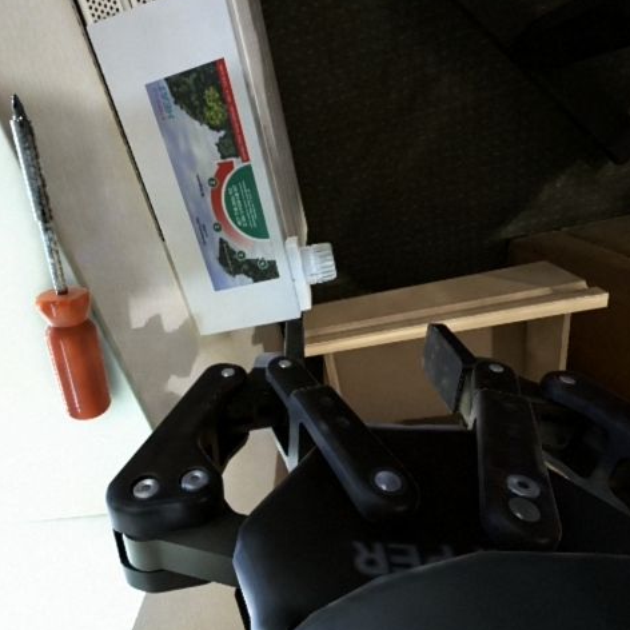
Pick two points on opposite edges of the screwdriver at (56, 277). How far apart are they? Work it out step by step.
True size ~ 17.3 cm
Edges: (13, 120), (95, 417)
Apparent size = sqrt((95 - 13)**2 + (417 - 120)**2) = 308 px
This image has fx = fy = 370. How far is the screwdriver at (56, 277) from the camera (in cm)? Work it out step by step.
Depth = focal length * true size / apparent size = 370 * 17.3 / 308 = 20.8 cm
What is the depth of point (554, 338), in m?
0.529
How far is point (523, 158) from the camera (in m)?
0.860
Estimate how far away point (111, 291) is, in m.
0.294
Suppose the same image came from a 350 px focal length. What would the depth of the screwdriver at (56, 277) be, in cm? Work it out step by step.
Depth = focal length * true size / apparent size = 350 * 17.3 / 308 = 19.7 cm
